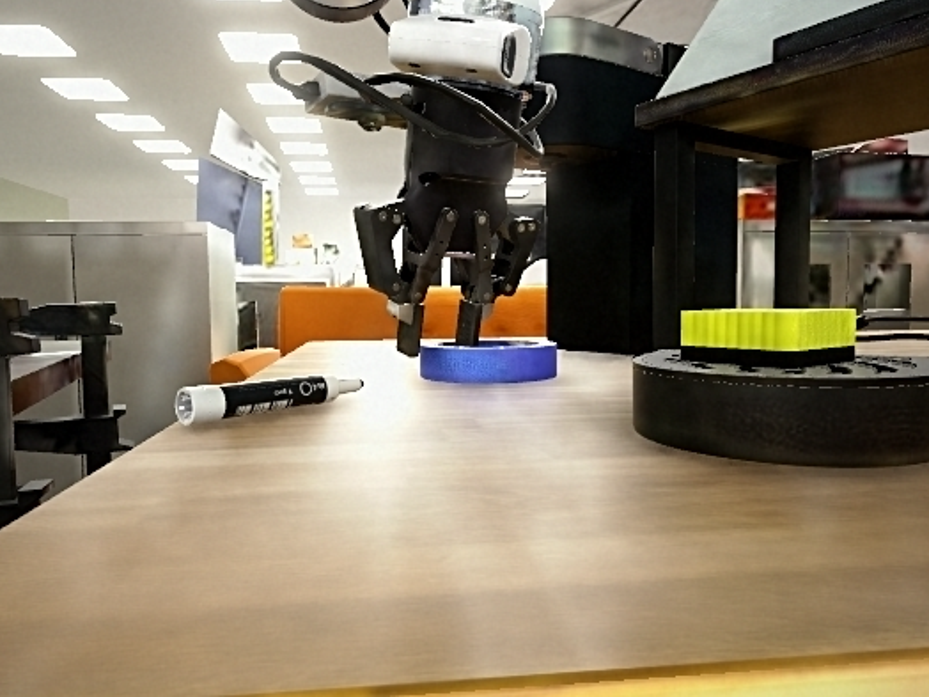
* **the blue tape roll at (470, 368) vs the white marker at (263, 401) nearer:** white marker
* **camera proximity the black board stand at (821, 103) vs the drip tray at (674, 401):** drip tray
* **the yellow sponge at (804, 330) est. width (centimeters):** 2.2
* **the yellow sponge at (804, 330) observed depth (centimeters):** 25.1
